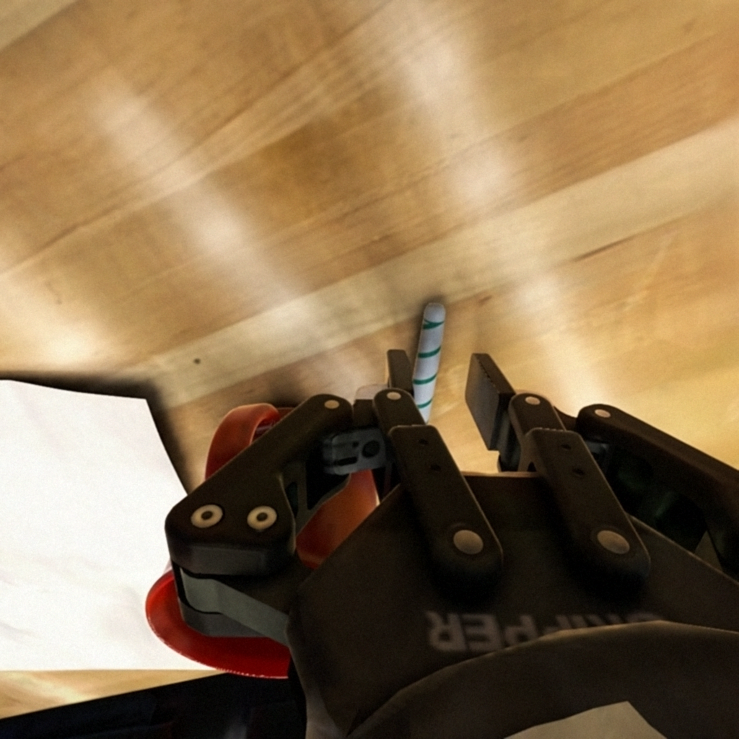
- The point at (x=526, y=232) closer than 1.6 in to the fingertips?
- No.
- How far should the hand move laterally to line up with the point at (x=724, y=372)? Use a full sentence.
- The lateral offset of the point at (x=724, y=372) from the gripper fingertips is 5.3 in to the right.
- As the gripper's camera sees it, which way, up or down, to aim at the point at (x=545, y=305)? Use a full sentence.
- To be aimed dead at the point at (x=545, y=305), I should move in my camera view up.
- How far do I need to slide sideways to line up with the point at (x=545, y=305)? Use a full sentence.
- The lateral move that lines the hand up with the point at (x=545, y=305) is 1.8 in to the right.
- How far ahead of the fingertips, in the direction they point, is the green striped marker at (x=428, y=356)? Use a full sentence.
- To be level with the green striped marker at (x=428, y=356), the gripper must still advance 0.2 in.
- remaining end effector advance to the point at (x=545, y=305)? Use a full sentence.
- Moving straight along its axis, the tool tip reaches the level of the point at (x=545, y=305) after 0.4 in.
